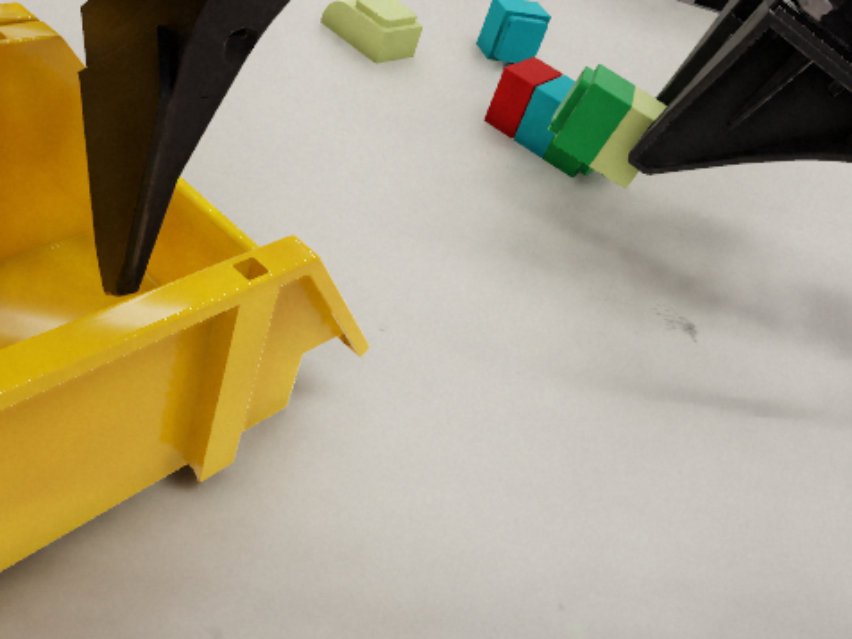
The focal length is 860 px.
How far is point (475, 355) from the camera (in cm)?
32.0
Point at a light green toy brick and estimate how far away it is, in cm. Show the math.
Pixel: (392, 34)
Endpoints: (343, 0), (415, 53)
Size in pixels = √((415 − 343)² + (53 − 0)²) = 89 px
True size ≈ 4.9 cm
Depth = focal length × true size / size in pixels = 860 × 4.9 / 89 = 47.3 cm
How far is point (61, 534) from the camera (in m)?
0.221
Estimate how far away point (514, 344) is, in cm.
33.1
